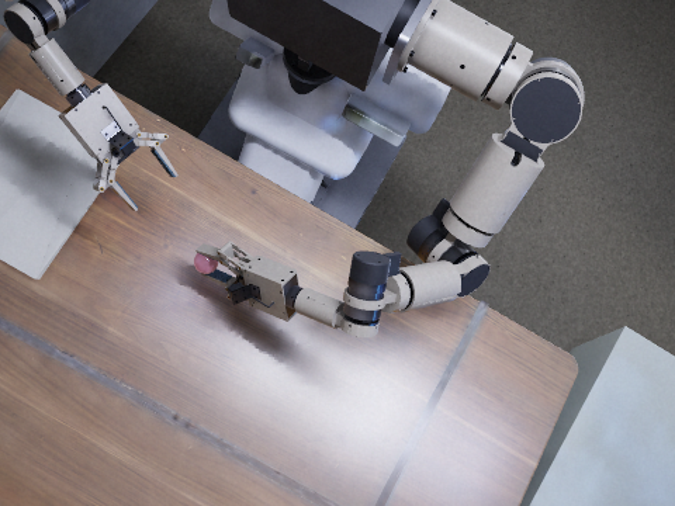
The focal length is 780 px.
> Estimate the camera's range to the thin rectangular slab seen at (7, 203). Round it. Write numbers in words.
five feet
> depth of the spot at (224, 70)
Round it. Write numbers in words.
eight feet
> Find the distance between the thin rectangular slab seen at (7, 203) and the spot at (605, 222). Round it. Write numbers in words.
six feet
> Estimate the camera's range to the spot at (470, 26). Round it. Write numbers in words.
four feet
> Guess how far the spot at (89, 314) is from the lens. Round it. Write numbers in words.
four feet
